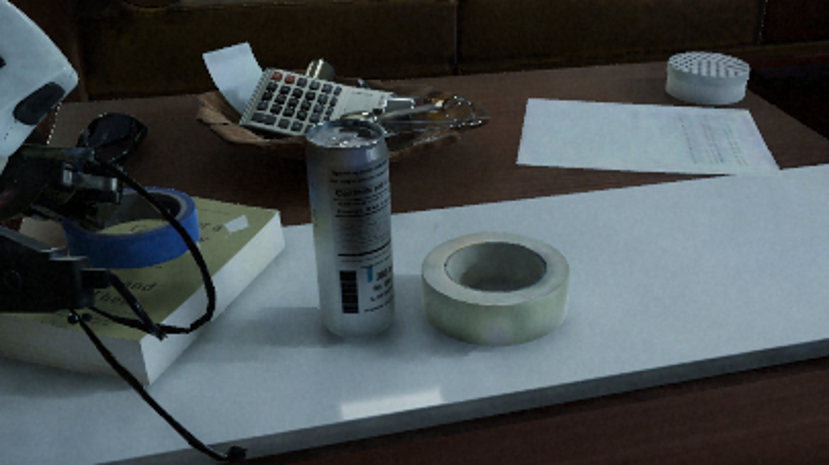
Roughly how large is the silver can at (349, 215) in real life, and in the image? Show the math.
Actual span ~ 16.1 cm
Edge pixels: (345, 118), (355, 337)
Apparent span = sqrt((355 - 345)**2 + (337 - 118)**2) = 219 px
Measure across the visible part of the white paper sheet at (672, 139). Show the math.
Actual span ~ 28.0 cm
Edge pixels: (522, 131), (765, 144)
Apparent span = sqrt((765 - 522)**2 + (144 - 131)**2) = 243 px
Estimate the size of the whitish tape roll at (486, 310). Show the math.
Actual span ~ 11.2 cm
Edge pixels: (422, 288), (569, 288)
Apparent span = 569 - 422 = 147 px
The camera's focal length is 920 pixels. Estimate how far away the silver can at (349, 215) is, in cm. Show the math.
Distance = focal length * actual span / apparent span = 920 * 16.1 / 219 = 67.6 cm
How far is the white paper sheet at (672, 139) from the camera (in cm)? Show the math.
Distance = focal length * actual span / apparent span = 920 * 28.0 / 243 = 106.0 cm
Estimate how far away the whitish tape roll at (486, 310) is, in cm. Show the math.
Distance = focal length * actual span / apparent span = 920 * 11.2 / 147 = 70.1 cm
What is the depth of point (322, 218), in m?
0.646
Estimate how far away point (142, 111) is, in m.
1.104
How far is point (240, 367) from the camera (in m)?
0.661
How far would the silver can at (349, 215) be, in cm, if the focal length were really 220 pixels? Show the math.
Distance = focal length * actual span / apparent span = 220 * 16.1 / 219 = 16.2 cm
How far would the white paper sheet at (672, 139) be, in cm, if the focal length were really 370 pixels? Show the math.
Distance = focal length * actual span / apparent span = 370 * 28.0 / 243 = 42.6 cm
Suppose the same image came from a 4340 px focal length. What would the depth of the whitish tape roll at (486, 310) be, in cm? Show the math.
Distance = focal length * actual span / apparent span = 4340 * 11.2 / 147 = 330.7 cm
